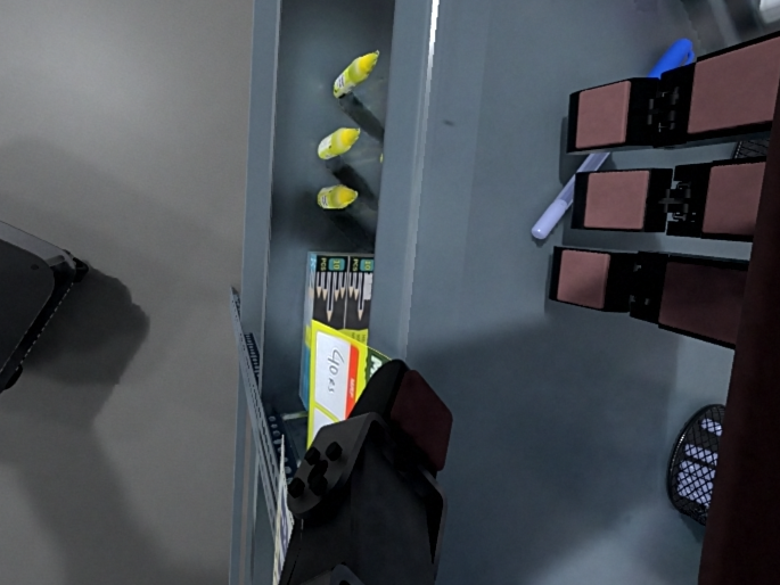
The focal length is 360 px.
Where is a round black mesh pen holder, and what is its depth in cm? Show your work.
Pixel: (688, 430)
Endpoints: (683, 513), (700, 408)
Span in the image = √((700 − 683)² + (513 − 408)²) = 106 px
Actual span ≈ 7.2 cm
Distance = focal length × actual span ÷ span in the image = 360 × 7.2 ÷ 106 = 24.5 cm
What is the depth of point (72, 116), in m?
1.12
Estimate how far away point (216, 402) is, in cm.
139.0
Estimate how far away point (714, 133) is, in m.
0.12
